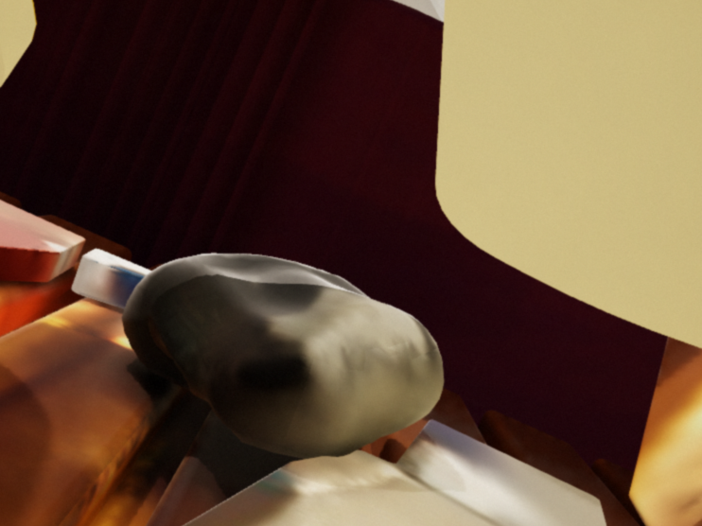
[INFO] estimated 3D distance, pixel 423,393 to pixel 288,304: 4.5cm
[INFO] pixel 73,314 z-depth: 28.6cm
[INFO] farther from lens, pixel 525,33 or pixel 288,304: Pixel 288,304
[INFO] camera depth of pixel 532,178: 18.4cm
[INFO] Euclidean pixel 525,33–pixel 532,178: 4.2cm
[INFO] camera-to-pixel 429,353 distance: 24.6cm
